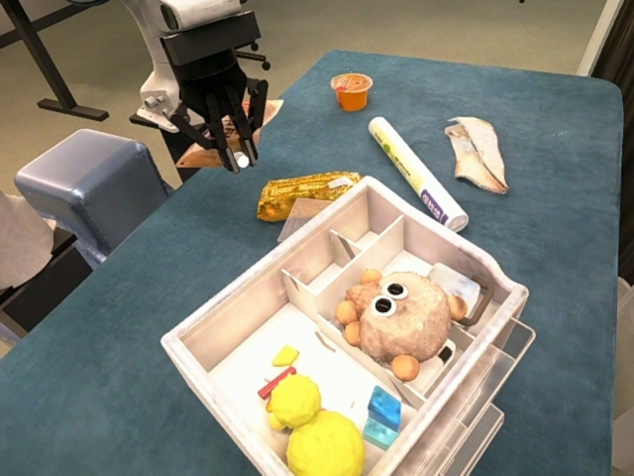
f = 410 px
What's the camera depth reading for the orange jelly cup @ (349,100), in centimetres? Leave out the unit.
89.6
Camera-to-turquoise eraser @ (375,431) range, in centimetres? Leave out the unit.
25.6
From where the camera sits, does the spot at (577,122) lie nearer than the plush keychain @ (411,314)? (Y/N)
N.
